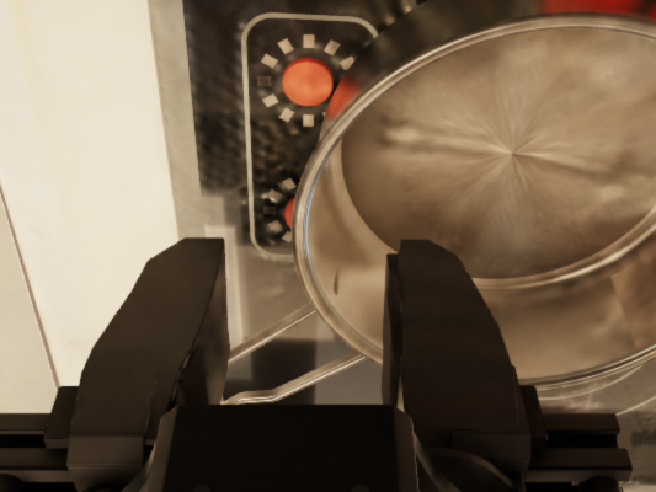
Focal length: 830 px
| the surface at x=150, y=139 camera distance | 7.8 inches |
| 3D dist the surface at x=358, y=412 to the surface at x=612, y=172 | 5.0 inches |
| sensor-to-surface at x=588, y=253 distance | 8.3 inches |
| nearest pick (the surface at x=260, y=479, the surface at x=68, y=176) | The surface at x=260, y=479 |
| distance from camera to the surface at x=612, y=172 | 7.7 inches |
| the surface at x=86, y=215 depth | 8.5 inches |
